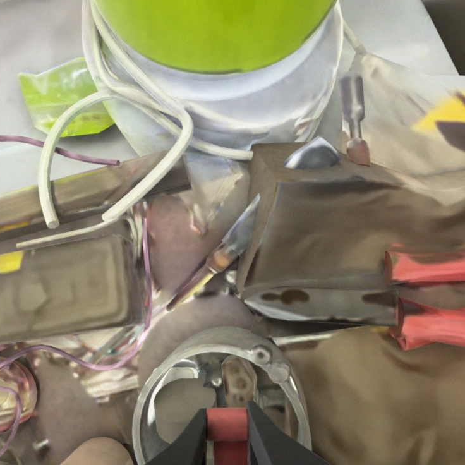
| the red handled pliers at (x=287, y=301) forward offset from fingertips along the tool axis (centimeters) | 4.7 |
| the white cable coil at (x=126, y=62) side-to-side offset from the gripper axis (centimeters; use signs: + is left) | +5.6 |
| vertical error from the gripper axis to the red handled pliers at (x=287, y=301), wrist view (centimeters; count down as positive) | -3.1 |
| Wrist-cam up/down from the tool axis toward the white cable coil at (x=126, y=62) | up |
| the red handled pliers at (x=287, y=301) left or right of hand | right |
